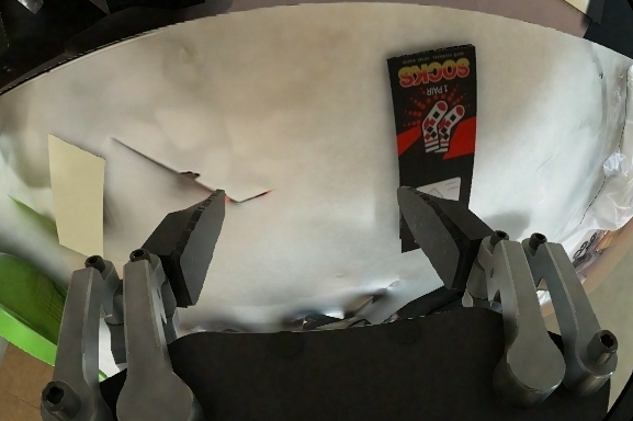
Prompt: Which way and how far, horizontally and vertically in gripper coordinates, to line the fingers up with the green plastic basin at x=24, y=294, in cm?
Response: Left: 38 cm, down: 19 cm.

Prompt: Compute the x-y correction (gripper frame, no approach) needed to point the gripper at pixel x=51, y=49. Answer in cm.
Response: Left: 26 cm, up: 11 cm.

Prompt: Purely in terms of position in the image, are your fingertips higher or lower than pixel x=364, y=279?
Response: Higher.

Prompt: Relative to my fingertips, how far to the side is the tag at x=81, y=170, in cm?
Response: Left: 19 cm.

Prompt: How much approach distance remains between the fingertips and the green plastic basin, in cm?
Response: 6 cm.

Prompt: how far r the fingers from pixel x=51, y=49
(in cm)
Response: 31 cm.

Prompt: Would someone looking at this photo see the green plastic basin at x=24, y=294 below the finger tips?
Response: Yes.

